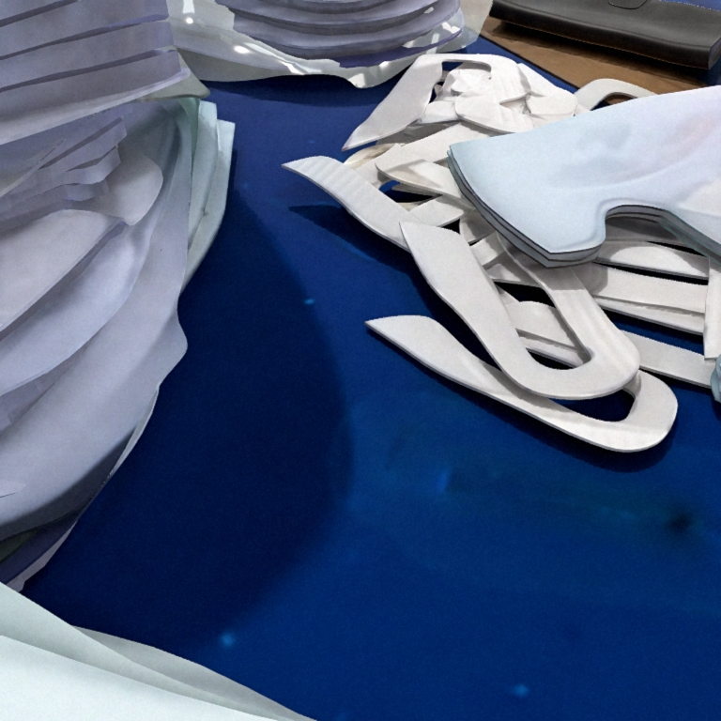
camera to the spot at (5, 347) distance pls
Tell me briefly. The depth is 249 mm.
How far is the spot at (467, 329) beyond the spot at (594, 610) as seen from the camera? Tell me briefly. That's about 99 mm.
Camera-to-spot at (345, 12) range? Tell me briefly. 518 mm from the camera.
In this image, is the spot at (358, 641) over 400 mm away from the camera? True or false? False.
Report the depth difference of the spot at (271, 23) with respect to the spot at (83, 708). Tell me briefly. It's 452 mm deeper.
